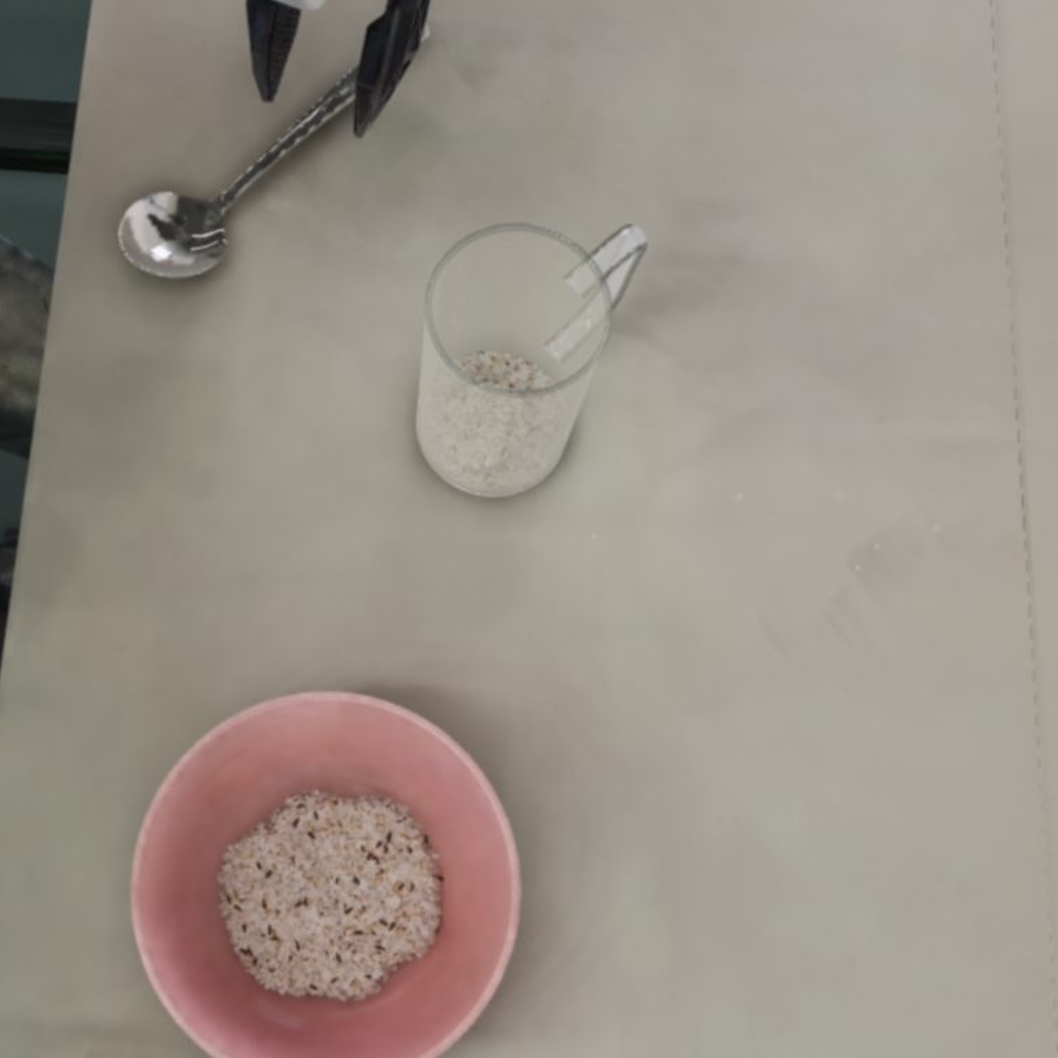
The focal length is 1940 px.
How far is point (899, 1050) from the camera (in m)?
0.705
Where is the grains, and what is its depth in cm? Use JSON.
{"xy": [365, 910], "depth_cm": 70.4}
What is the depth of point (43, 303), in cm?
97.8
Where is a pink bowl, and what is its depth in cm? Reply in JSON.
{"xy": [408, 1025], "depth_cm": 68.3}
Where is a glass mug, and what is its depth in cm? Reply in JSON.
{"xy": [497, 444], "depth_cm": 71.0}
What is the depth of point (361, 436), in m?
0.785
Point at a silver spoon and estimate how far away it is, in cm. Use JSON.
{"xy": [148, 226], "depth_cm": 80.8}
